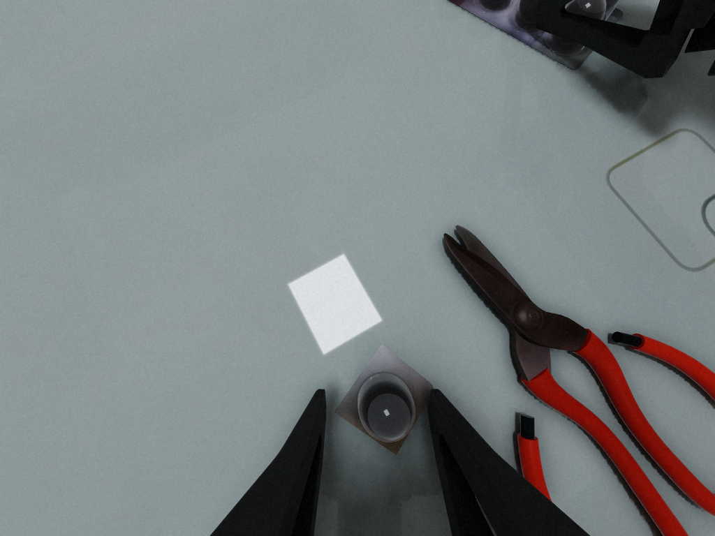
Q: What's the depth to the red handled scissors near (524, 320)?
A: 11.8 centimetres
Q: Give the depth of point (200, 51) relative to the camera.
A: 17.1 centimetres
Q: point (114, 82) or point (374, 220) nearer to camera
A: Point (374, 220)
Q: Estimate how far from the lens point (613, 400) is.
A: 11.5 centimetres
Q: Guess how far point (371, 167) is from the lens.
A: 14.9 centimetres
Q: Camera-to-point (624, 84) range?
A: 16.1 centimetres
